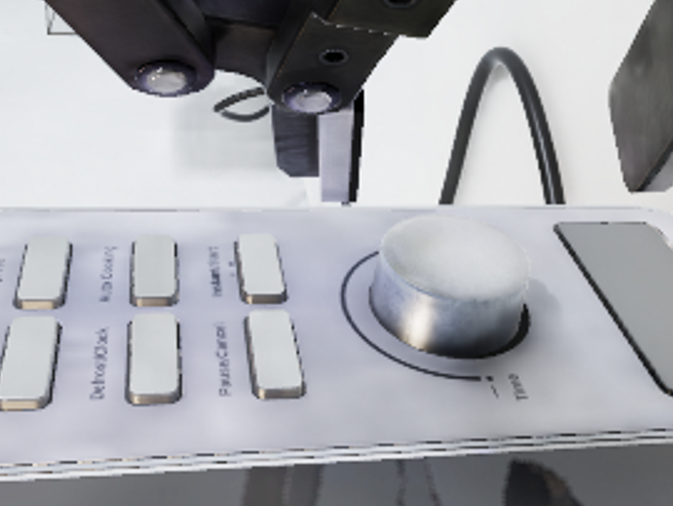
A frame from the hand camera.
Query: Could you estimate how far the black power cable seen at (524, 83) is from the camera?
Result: 346 mm.
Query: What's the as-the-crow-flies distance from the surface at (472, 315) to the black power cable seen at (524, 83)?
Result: 193 mm.
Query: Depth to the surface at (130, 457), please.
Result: 151 mm.
